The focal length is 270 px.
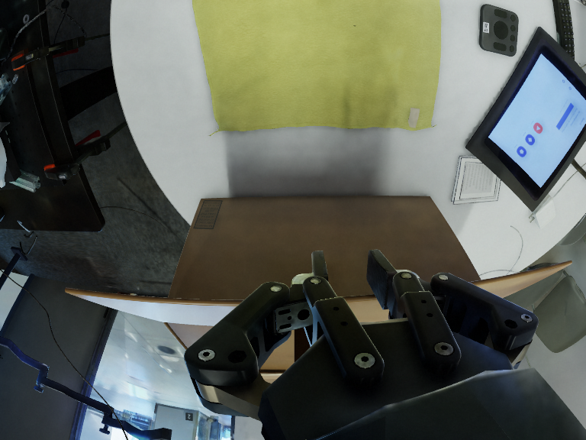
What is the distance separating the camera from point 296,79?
36.0 cm

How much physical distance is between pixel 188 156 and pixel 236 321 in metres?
0.416

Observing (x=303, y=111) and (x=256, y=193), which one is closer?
(x=303, y=111)

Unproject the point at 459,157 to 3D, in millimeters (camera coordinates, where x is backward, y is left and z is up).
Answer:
(-442, -320, 119)

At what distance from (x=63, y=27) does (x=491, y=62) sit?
1595 mm

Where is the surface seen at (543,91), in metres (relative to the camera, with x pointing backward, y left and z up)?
(-0.296, -0.451, 0.231)

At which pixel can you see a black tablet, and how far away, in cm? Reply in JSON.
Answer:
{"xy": [546, 81], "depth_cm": 28.5}

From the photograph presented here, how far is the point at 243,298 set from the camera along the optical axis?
337 mm

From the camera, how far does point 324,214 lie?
46.2 centimetres

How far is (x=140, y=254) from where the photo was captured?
1680mm

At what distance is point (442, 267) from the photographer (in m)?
0.363

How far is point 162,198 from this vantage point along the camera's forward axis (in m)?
1.375

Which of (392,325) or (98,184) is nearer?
(392,325)

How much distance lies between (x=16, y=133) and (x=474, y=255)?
114.4 centimetres

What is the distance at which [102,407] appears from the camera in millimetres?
411

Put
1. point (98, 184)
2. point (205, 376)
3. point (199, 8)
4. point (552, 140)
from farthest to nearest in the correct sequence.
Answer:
point (98, 184)
point (552, 140)
point (199, 8)
point (205, 376)

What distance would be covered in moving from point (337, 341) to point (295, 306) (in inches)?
1.58

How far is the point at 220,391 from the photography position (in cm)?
6.9
